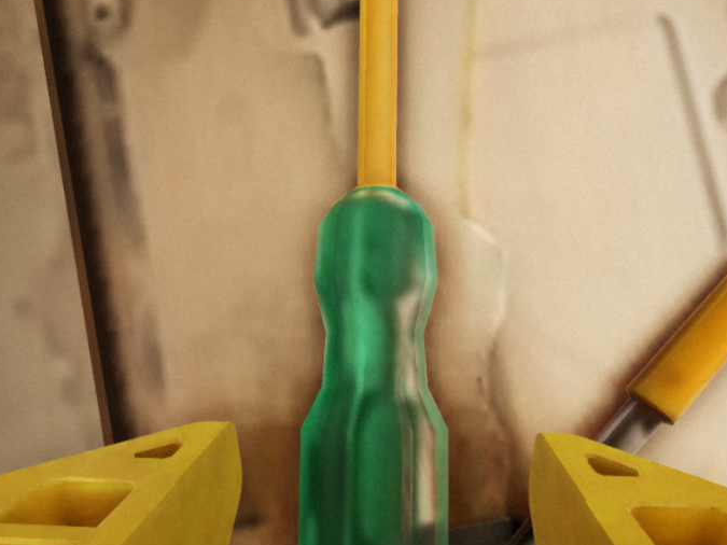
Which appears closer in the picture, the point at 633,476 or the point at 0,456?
the point at 633,476

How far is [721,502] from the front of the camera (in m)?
0.067

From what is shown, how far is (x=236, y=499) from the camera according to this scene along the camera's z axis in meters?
0.096

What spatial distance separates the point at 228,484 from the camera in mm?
92

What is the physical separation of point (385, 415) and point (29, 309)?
72 millimetres

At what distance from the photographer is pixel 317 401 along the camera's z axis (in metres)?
0.106

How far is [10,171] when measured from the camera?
0.123 m

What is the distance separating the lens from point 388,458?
0.315ft

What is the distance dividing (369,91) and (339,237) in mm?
30

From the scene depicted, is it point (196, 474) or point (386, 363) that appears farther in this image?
point (386, 363)

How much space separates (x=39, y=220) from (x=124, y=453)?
0.063 m

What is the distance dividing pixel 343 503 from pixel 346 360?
2.3 cm

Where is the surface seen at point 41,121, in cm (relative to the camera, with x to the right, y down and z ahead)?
(-6.4, -3.0, 12.4)

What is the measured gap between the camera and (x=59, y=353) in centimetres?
11.8

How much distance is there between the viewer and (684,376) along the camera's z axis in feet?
0.360

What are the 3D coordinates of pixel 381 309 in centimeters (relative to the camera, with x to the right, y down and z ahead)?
(0.3, 0.6, 10.3)

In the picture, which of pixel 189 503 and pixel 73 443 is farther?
pixel 73 443
